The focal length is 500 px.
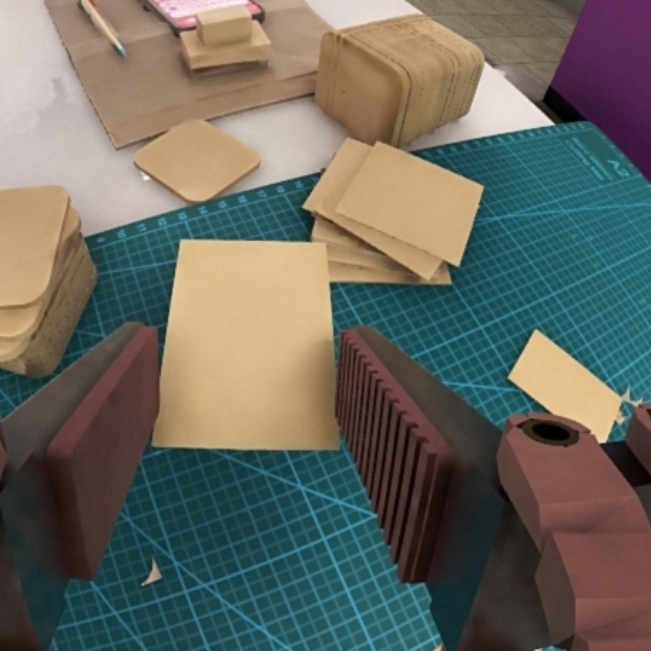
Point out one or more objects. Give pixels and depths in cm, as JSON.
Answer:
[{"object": "tan card", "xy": [430, 190], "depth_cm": 23.6}, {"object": "rounded tan tile", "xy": [193, 146], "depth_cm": 25.1}]

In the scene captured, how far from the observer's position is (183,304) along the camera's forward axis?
118 millimetres

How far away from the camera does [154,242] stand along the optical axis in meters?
0.216

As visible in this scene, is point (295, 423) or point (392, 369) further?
point (295, 423)

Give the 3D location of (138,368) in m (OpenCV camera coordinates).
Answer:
(-0.032, 0.007, 0.082)

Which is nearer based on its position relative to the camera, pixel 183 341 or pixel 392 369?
pixel 392 369

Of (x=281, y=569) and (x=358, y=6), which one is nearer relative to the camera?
(x=281, y=569)

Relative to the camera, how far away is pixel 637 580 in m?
0.024

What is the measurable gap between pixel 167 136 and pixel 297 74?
103 millimetres

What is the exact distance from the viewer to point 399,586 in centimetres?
15.9

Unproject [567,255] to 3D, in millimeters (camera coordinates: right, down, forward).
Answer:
(132, -37, 251)

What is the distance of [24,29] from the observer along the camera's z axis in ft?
1.049

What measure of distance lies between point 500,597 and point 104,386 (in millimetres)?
57

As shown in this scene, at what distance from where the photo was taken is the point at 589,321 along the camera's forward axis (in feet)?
0.756

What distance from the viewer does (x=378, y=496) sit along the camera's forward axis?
73 millimetres

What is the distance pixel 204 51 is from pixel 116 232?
145mm

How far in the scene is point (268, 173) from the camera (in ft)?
0.828

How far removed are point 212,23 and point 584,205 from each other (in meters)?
0.252
